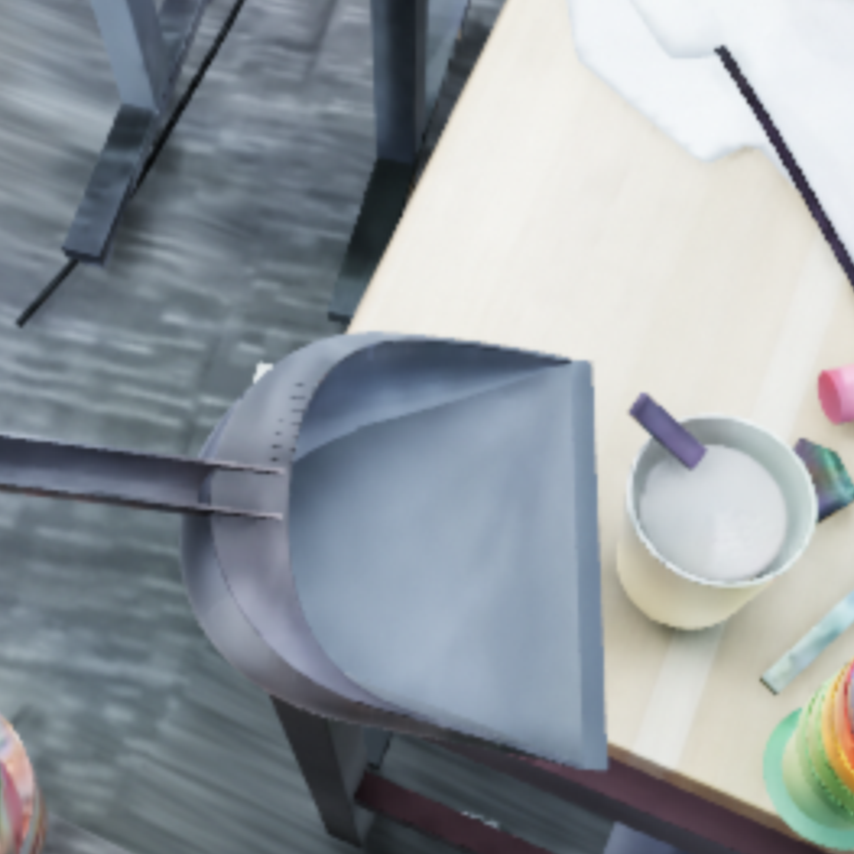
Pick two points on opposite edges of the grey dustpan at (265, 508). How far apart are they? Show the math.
Real size ≈ 15.5 cm
Endpoints: (233, 668), (297, 351)
Size in pixels = sqrt((297 - 233)^2 + (668 - 351)^2) = 323 px
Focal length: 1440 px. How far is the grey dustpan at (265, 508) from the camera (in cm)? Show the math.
Distance from the camera = focal length * real size / size in pixels = 1440 * 15.5 / 323 = 69.1 cm
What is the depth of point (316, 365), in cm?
70.2
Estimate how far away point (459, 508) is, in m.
0.745
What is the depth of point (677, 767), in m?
0.836
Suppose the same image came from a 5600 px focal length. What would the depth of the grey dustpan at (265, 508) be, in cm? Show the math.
Distance from the camera = focal length * real size / size in pixels = 5600 * 15.5 / 323 = 268.7 cm
